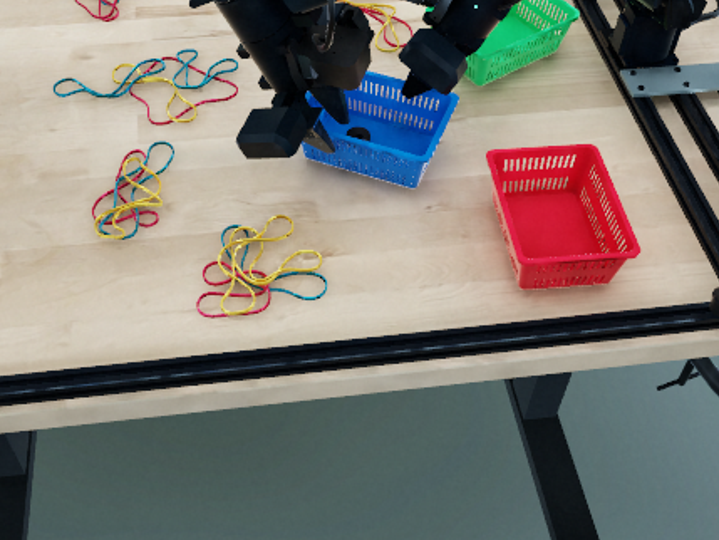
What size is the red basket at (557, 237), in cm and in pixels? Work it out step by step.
Actual span ≈ 14.8 cm
Edges: (543, 146), (584, 285)
Span in the image = √((584 − 543)² + (285 − 146)²) = 145 px
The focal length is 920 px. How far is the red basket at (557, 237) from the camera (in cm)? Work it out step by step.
Depth = focal length × actual span / span in the image = 920 × 14.8 / 145 = 93.9 cm
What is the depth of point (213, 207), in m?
0.957
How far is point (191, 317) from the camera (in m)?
0.864
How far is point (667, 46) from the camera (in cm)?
106.4
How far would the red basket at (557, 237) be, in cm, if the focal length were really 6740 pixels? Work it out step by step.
Depth = focal length × actual span / span in the image = 6740 × 14.8 / 145 = 687.9 cm
